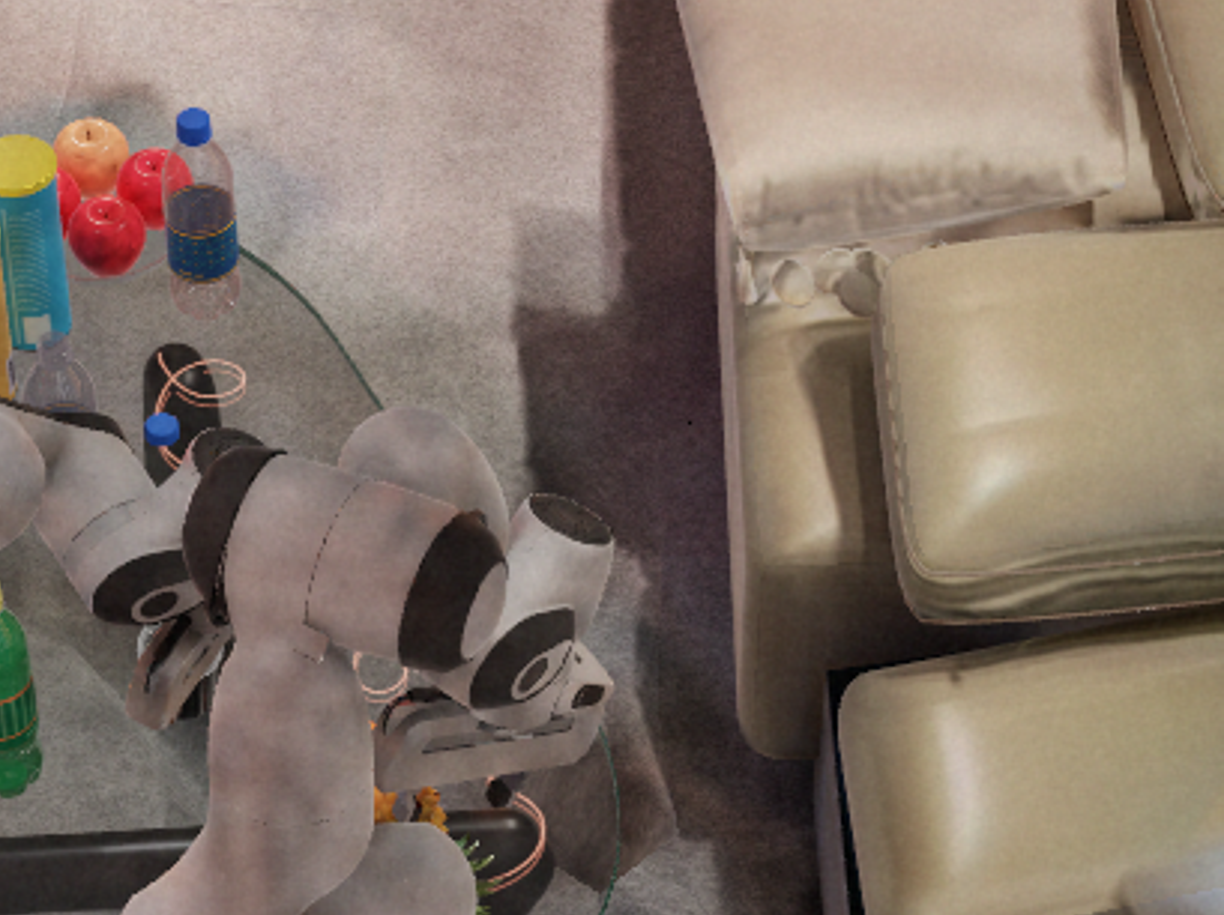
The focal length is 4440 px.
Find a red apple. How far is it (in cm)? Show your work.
Pixel: (106, 225)
Edge pixels: (79, 206), (136, 263)
Size in the image = √((136 - 79)² + (263 - 206)²) = 81 px
Physical size ≈ 7.2 cm
Depth = focal length × physical size / size in the image = 4440 × 7.2 / 81 = 394.7 cm
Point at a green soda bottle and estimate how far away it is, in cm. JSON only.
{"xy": [4, 755], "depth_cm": 357.2}
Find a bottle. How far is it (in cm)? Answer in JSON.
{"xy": [196, 177], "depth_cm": 385.7}
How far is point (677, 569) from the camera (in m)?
4.262
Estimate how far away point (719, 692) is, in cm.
415.5
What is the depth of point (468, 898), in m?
3.084
